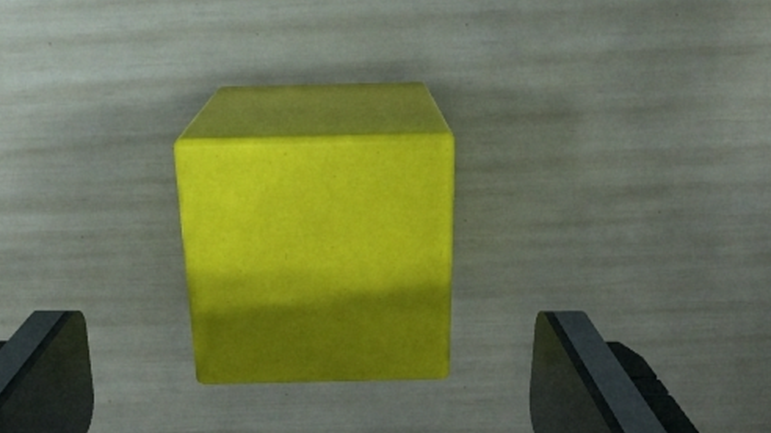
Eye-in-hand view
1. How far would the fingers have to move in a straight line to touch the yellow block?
1.8 centimetres
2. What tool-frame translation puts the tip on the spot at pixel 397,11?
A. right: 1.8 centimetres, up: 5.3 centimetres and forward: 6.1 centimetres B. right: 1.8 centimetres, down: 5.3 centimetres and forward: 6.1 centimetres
A.
